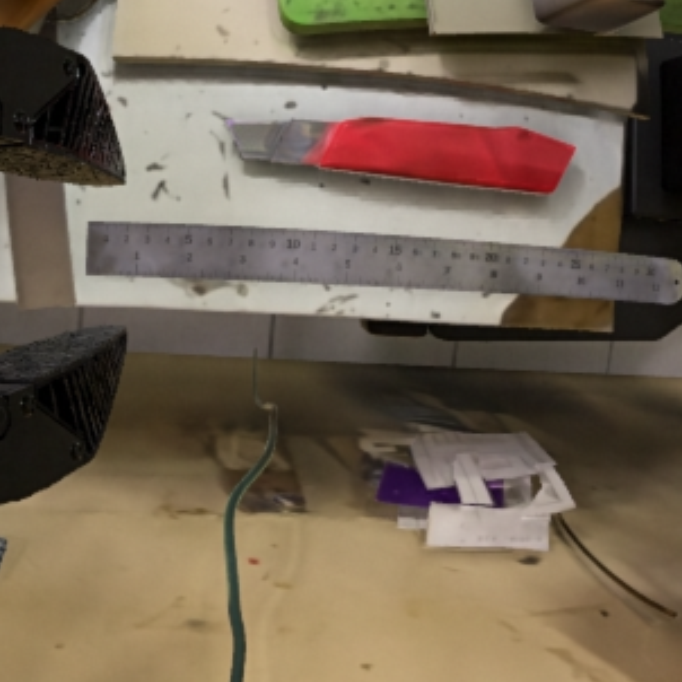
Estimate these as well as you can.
For this image, determine the depth of the silver metal ruler at 482,258.
A) 13 in
B) 8 in
A
I'd like the distance from the camera to the surface at 389,265.
A) 7 in
B) 13 in
B
Quick one: the surface at 226,14 nearer the lens than the surface at 10,127?
A) No
B) Yes
A
If I'm looking through this camera, how far away is the surface at 193,35?
A) 11 in
B) 39 in
C) 21 in
A
How much distance separates the camera from the surface at 369,281?
A) 13 in
B) 8 in
A
Range to the surface at 299,145?
A) 22 in
B) 12 in
C) 7 in
D) 4 in
B
Quick one: depth of the surface at 93,251?
A) 8 in
B) 18 in
C) 28 in
D) 12 in
D
